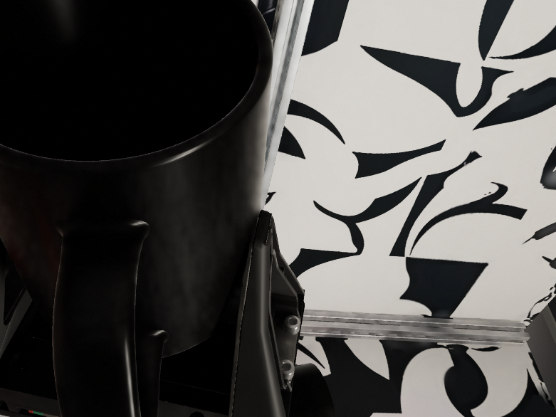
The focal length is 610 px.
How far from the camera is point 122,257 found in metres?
0.130

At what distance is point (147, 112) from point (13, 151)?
0.095 metres

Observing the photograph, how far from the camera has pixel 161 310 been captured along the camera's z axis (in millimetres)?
173

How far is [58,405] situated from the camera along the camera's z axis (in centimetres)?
21.8

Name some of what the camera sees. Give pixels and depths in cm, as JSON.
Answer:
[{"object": "black mug", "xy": [171, 98], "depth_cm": 20.8}]

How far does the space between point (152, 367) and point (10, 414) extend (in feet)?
0.307

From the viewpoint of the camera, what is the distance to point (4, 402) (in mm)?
235

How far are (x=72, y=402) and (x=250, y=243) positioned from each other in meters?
0.074

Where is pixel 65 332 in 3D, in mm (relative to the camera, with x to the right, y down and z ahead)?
(-42, 25, 121)

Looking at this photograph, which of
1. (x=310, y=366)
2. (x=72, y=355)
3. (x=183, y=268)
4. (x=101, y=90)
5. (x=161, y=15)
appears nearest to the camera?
(x=72, y=355)

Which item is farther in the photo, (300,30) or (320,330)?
(320,330)

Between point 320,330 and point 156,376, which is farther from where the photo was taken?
point 320,330

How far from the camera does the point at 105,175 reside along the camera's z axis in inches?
4.85

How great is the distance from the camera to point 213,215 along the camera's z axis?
15.1 cm

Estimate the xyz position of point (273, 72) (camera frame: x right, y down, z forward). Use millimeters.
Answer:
(-4, -140, 630)

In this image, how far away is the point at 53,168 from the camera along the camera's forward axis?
0.400 feet

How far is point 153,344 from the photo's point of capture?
0.593 ft

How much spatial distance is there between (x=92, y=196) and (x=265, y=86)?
0.046 meters
